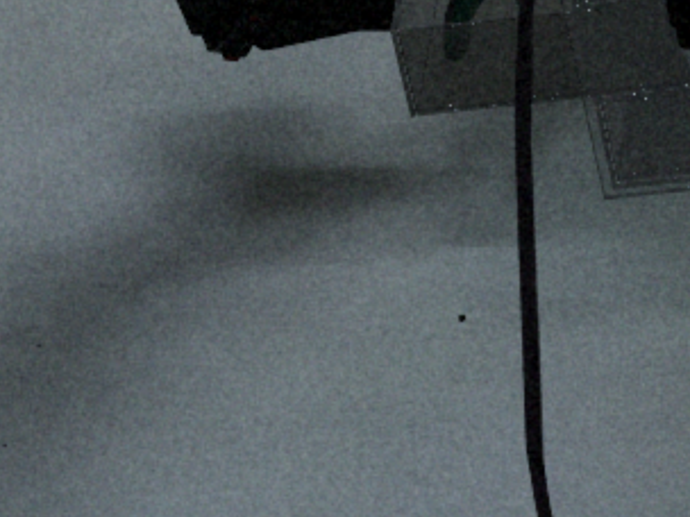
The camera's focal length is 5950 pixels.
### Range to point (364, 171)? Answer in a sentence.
From where the picture was taken, point (364, 171) is about 9.7 ft away.

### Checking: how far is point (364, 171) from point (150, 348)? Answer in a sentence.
Point (150, 348) lies at a distance from point (364, 171) of about 0.5 ft.

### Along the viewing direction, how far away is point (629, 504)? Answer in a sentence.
Seen from the camera, point (629, 504) lies at a depth of 8.9 ft.

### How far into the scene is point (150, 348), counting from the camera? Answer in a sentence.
Point (150, 348) lies at roughly 9.5 ft from the camera.

